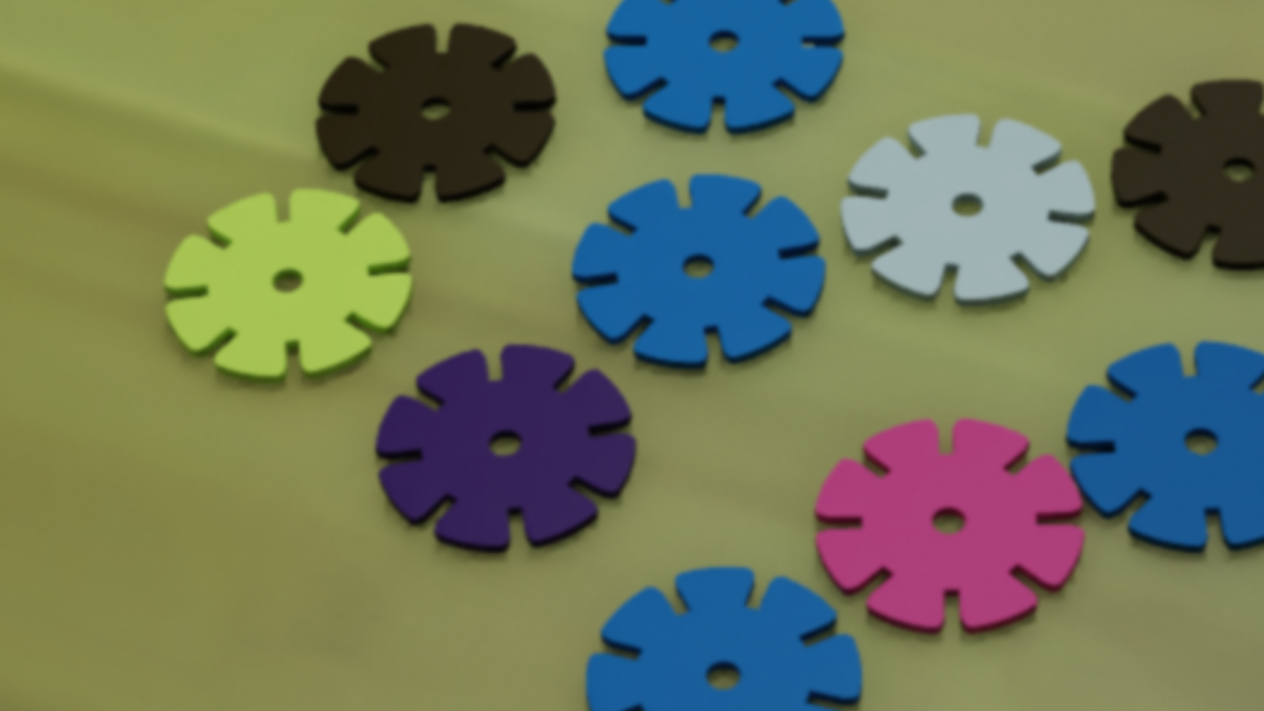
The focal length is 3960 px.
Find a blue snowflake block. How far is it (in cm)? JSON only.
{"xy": [681, 27], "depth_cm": 54.6}
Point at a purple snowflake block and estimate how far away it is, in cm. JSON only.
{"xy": [460, 482], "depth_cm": 49.9}
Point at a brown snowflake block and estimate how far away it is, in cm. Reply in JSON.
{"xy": [1250, 228], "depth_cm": 51.3}
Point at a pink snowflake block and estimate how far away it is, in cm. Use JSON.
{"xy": [932, 556], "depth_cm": 48.4}
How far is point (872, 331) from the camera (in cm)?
51.1
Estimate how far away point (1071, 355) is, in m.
0.505
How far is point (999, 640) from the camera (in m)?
0.478
